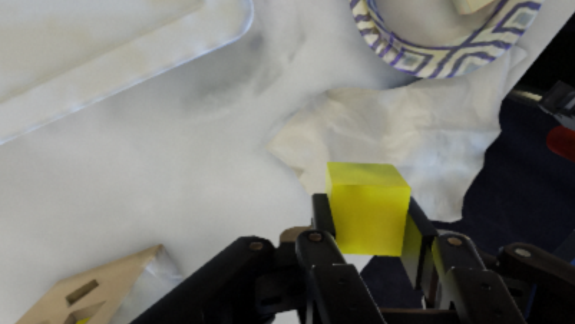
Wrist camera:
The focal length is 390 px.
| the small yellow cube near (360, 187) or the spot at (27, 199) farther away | the spot at (27, 199) |
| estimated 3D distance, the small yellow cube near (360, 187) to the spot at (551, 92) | 22.6 centimeters |
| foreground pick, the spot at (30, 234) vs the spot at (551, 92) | the spot at (551, 92) |
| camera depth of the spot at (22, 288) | 45.3 centimeters |
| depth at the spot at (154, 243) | 42.4 centimeters |
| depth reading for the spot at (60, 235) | 42.8 centimeters |
